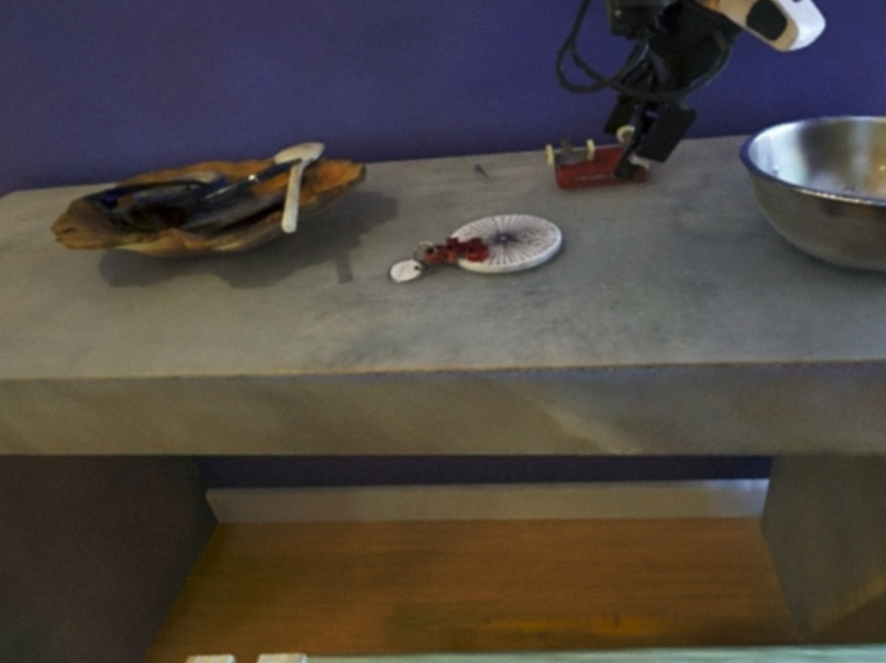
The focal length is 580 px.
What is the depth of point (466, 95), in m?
0.752
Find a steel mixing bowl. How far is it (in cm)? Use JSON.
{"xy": [835, 171], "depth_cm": 52.4}
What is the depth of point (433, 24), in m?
0.711
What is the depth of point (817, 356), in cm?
36.1
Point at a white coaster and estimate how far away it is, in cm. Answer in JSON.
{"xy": [537, 241], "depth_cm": 52.1}
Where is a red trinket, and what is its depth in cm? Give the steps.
Location: (397, 273)
Opposite edges: (388, 269), (482, 243)
Apparent span = √((482 − 388)² + (269 − 243)²) = 98 px
Physical span ≈ 8.6 cm
Distance = focal length × physical span ÷ apparent span = 580 × 8.6 ÷ 98 = 50.9 cm
